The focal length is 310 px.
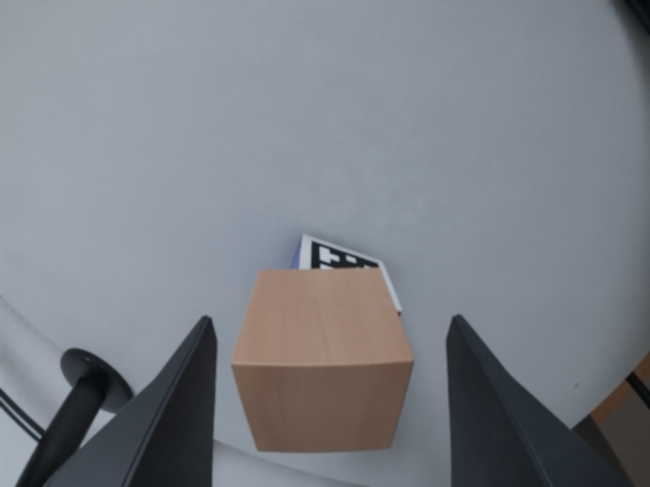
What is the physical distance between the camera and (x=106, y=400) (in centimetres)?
18.1

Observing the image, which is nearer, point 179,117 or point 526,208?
point 179,117

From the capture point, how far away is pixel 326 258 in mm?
125

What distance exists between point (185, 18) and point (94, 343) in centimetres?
20.6

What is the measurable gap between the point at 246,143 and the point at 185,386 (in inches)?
3.78

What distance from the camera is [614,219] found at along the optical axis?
0.466ft

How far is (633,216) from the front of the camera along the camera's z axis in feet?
0.464

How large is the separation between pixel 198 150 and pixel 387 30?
9.5cm

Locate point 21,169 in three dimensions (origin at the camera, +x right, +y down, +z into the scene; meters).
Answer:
(-0.179, -0.044, 0.119)

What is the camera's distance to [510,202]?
0.450 ft

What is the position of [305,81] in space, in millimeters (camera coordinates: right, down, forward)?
(-8, -65, 114)

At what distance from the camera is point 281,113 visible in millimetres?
120

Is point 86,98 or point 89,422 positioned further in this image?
point 89,422

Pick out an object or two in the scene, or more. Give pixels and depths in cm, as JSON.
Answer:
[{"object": "wooden cube", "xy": [314, 352], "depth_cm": 6.3}]

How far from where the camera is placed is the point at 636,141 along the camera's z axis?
12.1 cm

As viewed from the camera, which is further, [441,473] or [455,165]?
[441,473]

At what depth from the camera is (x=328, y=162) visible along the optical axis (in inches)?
5.06

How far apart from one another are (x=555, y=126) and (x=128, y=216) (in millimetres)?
220
